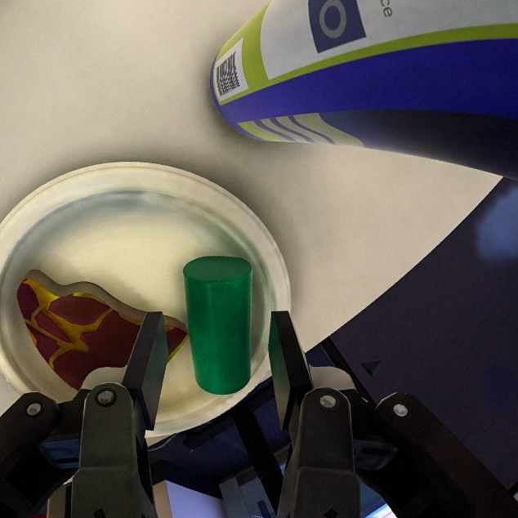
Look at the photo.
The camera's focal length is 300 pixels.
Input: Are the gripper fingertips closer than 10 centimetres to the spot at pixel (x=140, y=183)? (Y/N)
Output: Y
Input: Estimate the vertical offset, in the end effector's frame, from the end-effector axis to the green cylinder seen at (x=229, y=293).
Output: up by 1.1 centimetres
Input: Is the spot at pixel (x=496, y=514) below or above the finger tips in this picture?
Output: below
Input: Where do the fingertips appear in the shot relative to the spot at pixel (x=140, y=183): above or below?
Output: below
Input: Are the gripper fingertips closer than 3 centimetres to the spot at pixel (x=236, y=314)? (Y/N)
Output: Y
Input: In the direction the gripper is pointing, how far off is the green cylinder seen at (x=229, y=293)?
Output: 0.9 centimetres
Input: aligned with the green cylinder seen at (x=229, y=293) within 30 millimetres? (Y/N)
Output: Y
